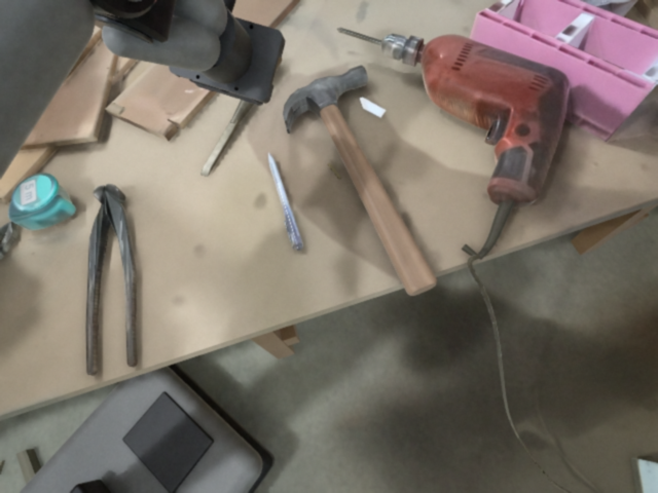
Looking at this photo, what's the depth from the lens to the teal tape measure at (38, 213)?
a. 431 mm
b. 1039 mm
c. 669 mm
a.
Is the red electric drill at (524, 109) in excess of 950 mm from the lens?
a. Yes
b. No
b.
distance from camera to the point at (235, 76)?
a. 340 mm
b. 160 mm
a.
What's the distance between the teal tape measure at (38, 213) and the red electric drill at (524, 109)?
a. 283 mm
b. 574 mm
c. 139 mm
b.
